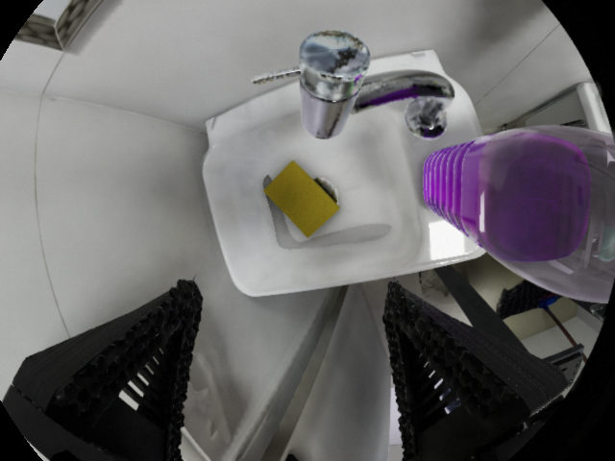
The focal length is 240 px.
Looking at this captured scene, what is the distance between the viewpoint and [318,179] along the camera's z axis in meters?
0.41

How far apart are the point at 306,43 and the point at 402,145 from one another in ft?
0.78

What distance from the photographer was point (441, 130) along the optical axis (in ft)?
0.82

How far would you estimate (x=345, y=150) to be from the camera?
378 mm

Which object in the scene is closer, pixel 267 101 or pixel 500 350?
pixel 500 350

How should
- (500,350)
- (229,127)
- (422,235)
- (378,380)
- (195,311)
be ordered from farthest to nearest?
(378,380) > (229,127) > (422,235) > (195,311) > (500,350)

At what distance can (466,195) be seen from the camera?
13.3 centimetres

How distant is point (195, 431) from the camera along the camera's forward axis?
0.480 ft

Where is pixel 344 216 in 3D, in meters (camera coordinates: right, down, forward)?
(0.062, -0.023, 0.403)

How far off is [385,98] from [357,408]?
787 mm

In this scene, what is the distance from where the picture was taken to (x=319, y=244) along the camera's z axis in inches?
16.17

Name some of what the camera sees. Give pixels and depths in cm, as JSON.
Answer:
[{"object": "chrome tap", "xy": [345, 60], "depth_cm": 8.0}]

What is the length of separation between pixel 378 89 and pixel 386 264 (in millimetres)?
250

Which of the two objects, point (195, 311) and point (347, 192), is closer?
point (195, 311)

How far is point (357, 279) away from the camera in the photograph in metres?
0.32

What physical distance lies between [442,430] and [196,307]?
103 mm

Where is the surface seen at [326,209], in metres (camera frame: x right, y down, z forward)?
(0.030, -0.033, 0.389)

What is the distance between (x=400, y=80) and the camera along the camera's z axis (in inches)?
4.80
